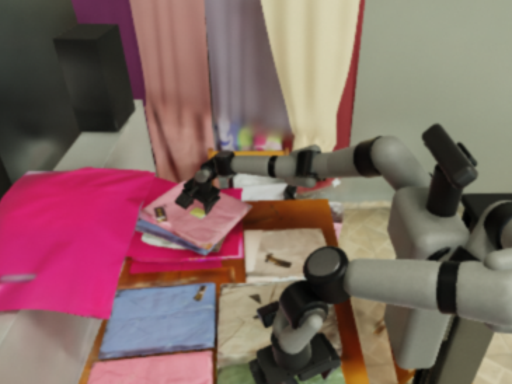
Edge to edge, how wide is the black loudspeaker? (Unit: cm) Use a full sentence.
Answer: The estimated width of the black loudspeaker is 20 centimeters.
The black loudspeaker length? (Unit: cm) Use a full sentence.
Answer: Physically, the black loudspeaker is about 33 centimeters in length.
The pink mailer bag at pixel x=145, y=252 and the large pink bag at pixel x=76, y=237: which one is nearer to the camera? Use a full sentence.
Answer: Comparing the pink mailer bag at pixel x=145, y=252 and the large pink bag at pixel x=76, y=237, the smaller distance from the camera belongs to the large pink bag.
